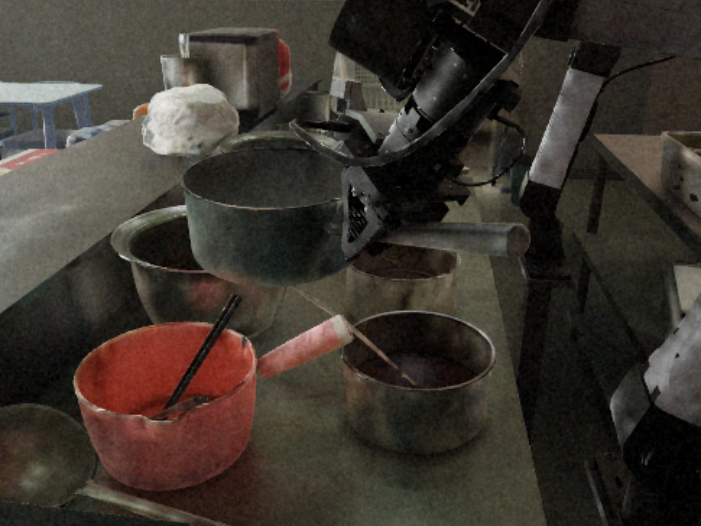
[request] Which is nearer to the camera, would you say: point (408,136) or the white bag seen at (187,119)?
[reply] point (408,136)
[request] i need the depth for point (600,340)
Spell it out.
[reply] two thousand two hundred seventy-seven millimetres
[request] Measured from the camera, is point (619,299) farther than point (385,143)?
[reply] yes
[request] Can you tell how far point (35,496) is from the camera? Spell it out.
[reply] six hundred thirty-eight millimetres
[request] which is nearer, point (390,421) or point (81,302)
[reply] point (390,421)
